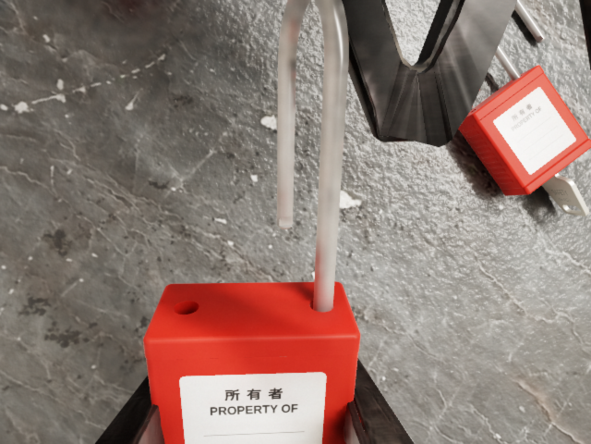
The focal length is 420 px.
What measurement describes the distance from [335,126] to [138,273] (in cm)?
15.9

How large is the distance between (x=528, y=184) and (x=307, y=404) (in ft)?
0.519

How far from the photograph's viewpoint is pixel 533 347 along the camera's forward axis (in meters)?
0.216

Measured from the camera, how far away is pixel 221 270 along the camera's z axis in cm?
20.2

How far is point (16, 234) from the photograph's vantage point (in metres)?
0.194

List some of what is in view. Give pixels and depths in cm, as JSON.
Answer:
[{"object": "red padlock", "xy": [534, 116], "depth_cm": 18.7}]

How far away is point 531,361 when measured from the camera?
0.216 meters

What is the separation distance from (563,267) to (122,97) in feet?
0.768

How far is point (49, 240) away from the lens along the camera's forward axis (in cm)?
19.5

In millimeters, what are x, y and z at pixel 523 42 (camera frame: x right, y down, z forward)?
(112, -89, 206)

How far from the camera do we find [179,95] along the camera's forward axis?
196 millimetres

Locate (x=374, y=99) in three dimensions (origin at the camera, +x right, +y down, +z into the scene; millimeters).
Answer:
(15, -23, 79)

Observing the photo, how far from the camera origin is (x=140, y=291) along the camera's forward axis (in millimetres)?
200

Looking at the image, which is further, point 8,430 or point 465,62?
point 8,430

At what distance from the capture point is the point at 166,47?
194mm

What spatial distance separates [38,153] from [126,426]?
0.538 feet

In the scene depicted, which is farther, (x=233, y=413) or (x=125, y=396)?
(x=125, y=396)
